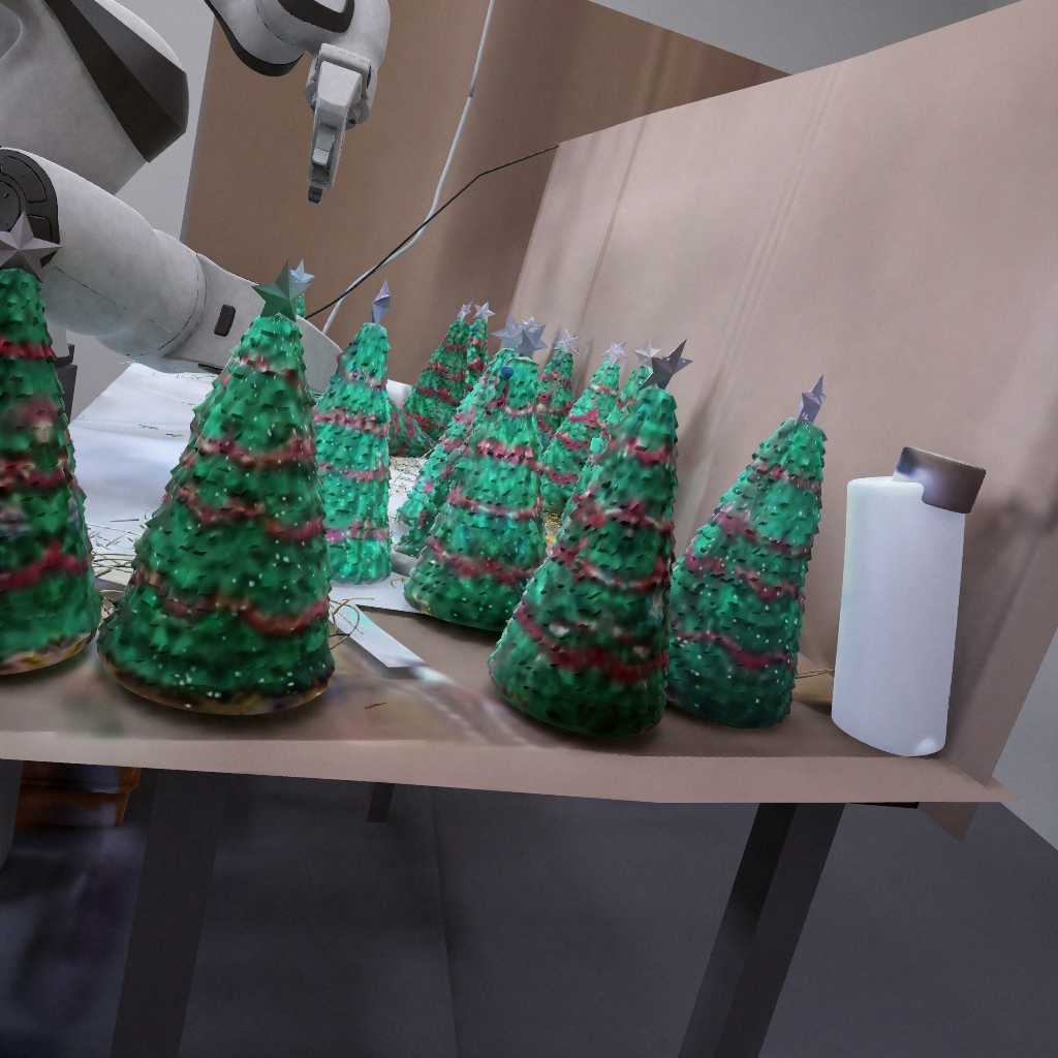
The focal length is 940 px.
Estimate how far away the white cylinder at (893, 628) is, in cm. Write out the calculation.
Physical span ≈ 17.8 cm
Edge pixels: (876, 747), (921, 449)
Span in pixels = √((921 - 876)² + (747 - 449)²) = 301 px
Depth = focal length · physical span / span in pixels = 940 · 17.8 / 301 = 55.6 cm
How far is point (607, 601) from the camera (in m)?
0.479
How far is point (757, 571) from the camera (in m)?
0.542
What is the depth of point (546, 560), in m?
0.518
